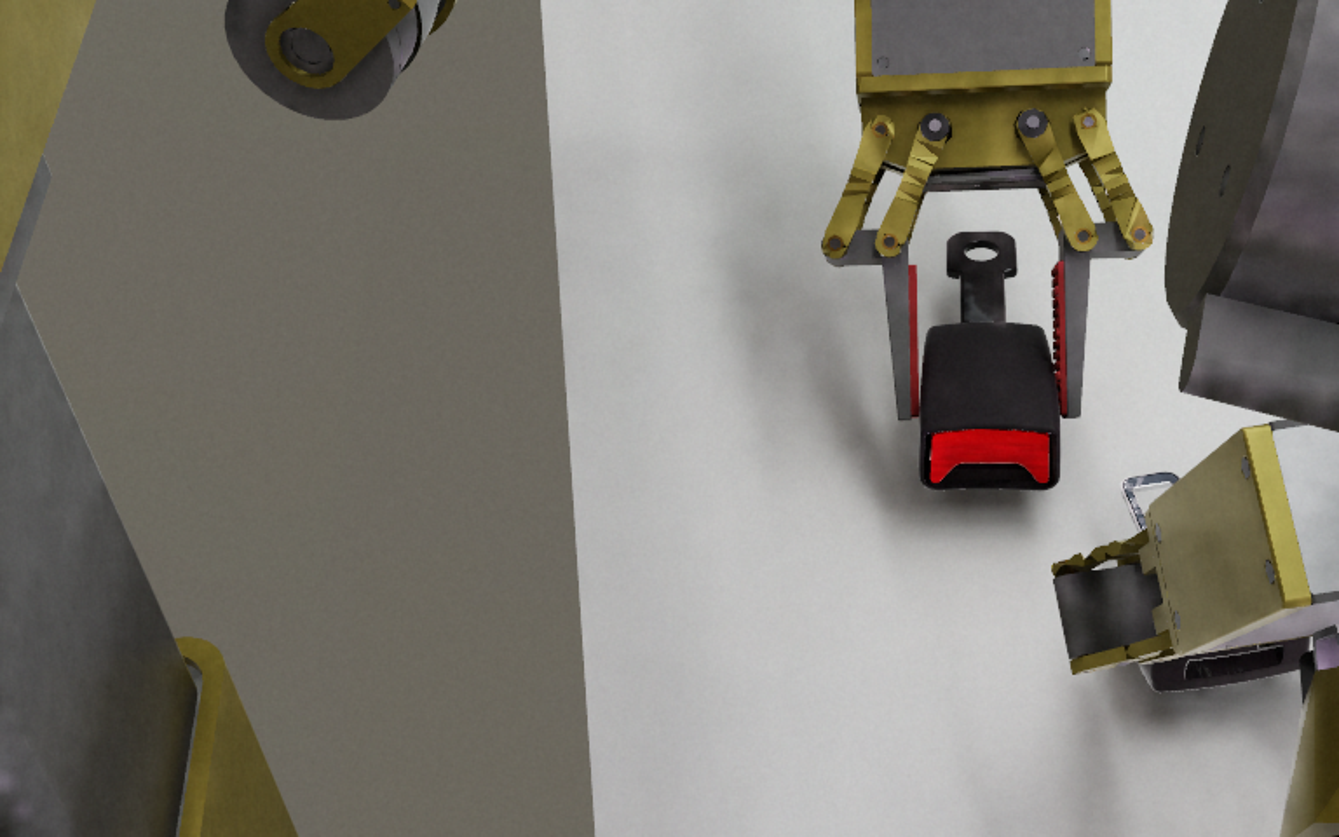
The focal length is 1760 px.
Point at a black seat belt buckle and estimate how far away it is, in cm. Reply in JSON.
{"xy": [970, 400], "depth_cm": 63.1}
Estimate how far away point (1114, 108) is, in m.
0.856
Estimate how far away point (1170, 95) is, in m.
0.859
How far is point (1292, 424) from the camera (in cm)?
37.8
